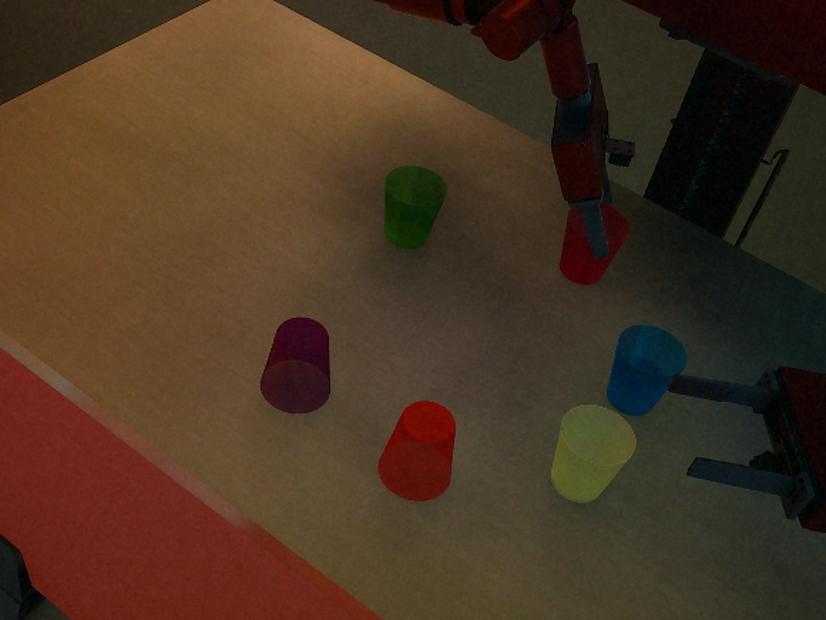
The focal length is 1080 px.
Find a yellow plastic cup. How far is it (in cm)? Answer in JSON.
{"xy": [590, 429], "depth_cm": 113.5}
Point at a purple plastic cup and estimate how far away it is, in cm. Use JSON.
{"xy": [288, 374], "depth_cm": 112.2}
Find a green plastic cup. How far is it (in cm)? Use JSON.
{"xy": [420, 200], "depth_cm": 137.4}
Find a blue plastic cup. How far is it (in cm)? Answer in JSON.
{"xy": [638, 386], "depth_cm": 117.7}
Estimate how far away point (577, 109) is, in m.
1.202
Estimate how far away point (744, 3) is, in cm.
123.2
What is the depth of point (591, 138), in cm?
116.5
